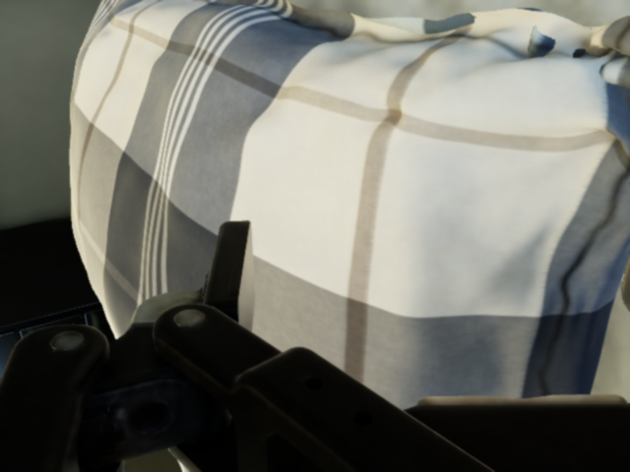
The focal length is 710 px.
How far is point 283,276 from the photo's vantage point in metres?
0.308

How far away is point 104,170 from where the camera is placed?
0.473m

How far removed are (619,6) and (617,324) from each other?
5.27 inches

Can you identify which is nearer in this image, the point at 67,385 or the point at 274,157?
the point at 67,385

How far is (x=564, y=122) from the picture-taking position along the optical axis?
0.741ft

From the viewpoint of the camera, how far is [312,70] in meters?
0.302

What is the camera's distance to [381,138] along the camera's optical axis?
25.8 cm

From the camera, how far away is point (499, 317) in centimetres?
27.6

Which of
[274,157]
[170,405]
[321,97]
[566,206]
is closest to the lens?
[170,405]

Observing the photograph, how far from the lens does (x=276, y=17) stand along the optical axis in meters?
0.371

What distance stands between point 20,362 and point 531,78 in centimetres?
18.1

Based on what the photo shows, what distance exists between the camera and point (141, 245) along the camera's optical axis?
1.380ft

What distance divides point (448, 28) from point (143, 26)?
10.80 inches

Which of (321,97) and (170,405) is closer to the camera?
(170,405)

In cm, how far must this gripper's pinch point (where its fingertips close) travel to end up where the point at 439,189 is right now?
8.2

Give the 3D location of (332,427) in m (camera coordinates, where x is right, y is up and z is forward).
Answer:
(0.002, -0.023, 0.086)

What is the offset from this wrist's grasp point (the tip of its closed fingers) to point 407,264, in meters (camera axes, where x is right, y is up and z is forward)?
(0.006, -0.012, 0.093)

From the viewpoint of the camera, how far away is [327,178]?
0.282 meters

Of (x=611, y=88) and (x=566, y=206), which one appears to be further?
(x=566, y=206)

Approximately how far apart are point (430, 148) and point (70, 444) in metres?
0.183

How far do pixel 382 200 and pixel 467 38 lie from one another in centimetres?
6.7

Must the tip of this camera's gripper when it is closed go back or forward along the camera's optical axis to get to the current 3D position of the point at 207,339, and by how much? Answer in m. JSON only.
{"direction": "back", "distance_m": 0.064}

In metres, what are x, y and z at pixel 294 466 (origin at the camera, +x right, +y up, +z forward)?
(-0.003, -0.033, 0.101)

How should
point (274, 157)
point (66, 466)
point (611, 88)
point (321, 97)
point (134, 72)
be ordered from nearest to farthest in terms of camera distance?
point (66, 466) < point (611, 88) < point (321, 97) < point (274, 157) < point (134, 72)

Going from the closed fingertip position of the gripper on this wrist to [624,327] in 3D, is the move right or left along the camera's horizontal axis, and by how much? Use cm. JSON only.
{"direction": "right", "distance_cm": 10.2}

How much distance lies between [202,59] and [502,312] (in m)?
0.205

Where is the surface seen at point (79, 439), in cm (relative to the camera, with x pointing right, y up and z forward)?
(-3.6, -3.1, 10.9)
